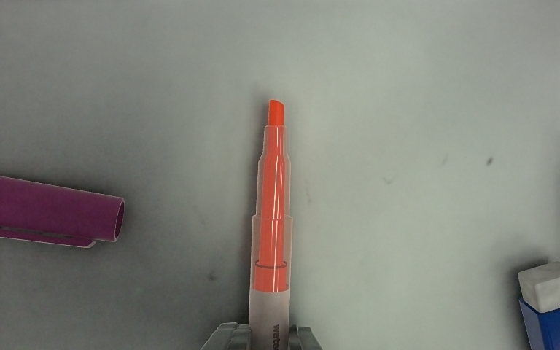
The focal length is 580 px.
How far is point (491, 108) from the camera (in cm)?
14.8
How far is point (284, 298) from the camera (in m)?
0.139
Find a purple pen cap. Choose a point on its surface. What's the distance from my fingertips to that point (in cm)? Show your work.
Where the fingertips would meet: pixel (268, 318), depth ≈ 14.0 cm
Purple pen cap: pixel (39, 201), depth ≈ 13.5 cm
Forward = object depth - fingertip depth = 13.5 - 14.0 = -0.5 cm
Right of the fingertips ≈ -5.3 cm
Down from the fingertips ≈ -2.8 cm
Distance = sqrt(forward^2 + right^2 + down^2) = sqrt((-0.5)^2 + (-5.3)^2 + (-2.8)^2) = 6.0 cm
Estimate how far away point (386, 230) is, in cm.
15.1
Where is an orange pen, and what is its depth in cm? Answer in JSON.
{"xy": [265, 230], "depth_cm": 13.7}
